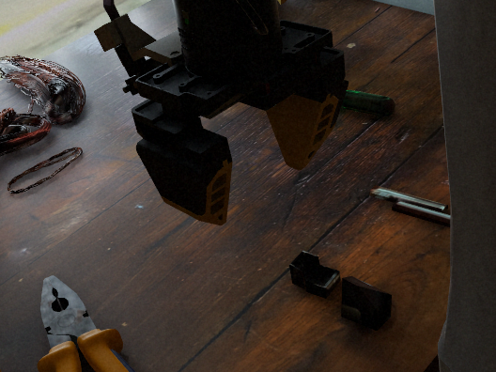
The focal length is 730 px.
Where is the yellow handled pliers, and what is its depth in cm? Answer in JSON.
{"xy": [71, 330], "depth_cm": 48.7}
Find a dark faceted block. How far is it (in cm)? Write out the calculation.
Position in the image: (356, 305)
Endpoints: (342, 294), (390, 313)
Size in the image = sqrt((390 - 342)**2 + (313 - 294)**2) = 52 px
Actual size ~ 3.2 cm
Distance from the camera = focal length * actual size / size in the image = 730 * 3.2 / 52 = 44.9 cm
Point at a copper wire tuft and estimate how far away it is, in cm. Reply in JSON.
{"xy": [63, 84], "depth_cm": 80.2}
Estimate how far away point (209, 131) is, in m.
0.41
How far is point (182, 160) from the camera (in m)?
0.41
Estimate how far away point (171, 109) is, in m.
0.41
